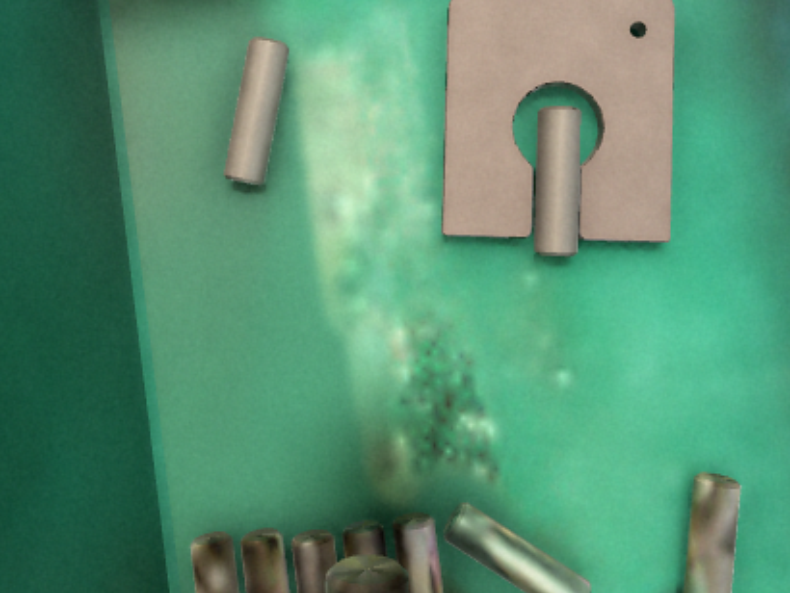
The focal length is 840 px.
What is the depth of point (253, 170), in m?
0.189
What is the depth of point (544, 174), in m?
0.185
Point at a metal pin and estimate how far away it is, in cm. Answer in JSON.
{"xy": [509, 559], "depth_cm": 18.1}
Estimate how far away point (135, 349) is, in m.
0.194
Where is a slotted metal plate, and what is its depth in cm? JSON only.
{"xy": [619, 68], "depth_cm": 18.6}
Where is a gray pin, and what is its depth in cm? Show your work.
Location: (550, 210)
Endpoints: (555, 255), (559, 106)
Apparent size = √((559 − 555)² + (255 − 106)²) = 149 px
Physical size ≈ 3.3 cm
Distance from the camera = focal length × physical size / apparent size = 840 × 3.3 / 149 = 18.6 cm
